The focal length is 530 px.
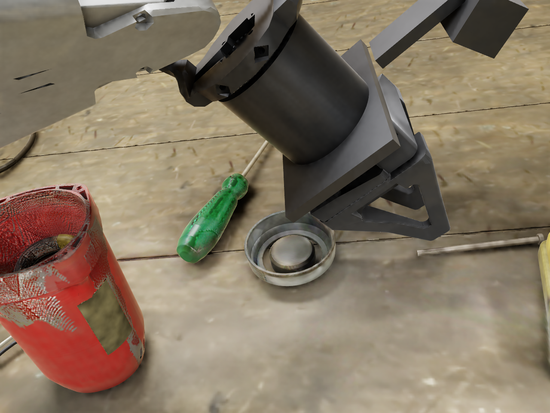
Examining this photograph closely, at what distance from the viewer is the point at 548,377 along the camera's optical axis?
281mm

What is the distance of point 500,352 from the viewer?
296 millimetres

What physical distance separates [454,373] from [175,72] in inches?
8.66

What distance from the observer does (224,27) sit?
27.58 inches

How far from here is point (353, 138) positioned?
10.00 inches

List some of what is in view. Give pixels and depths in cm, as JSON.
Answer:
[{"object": "green handled screwdriver", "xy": [211, 216], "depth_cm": 38.3}, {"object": "long bolt", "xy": [489, 245], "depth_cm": 34.9}]

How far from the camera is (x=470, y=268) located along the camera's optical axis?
343 mm

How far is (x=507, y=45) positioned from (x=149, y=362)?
47.4 centimetres

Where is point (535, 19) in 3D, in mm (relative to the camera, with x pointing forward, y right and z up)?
(588, 290, 208)

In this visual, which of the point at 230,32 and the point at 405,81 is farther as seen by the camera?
the point at 405,81

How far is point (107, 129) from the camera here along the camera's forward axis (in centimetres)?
54.5

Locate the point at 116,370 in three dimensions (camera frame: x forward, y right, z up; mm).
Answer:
(301, -91, -94)

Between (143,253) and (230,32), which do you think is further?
(143,253)

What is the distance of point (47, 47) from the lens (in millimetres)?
180

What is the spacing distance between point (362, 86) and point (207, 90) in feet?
0.26

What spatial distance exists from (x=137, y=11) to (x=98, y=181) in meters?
0.31

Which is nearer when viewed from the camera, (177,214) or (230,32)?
(230,32)

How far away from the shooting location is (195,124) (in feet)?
1.73
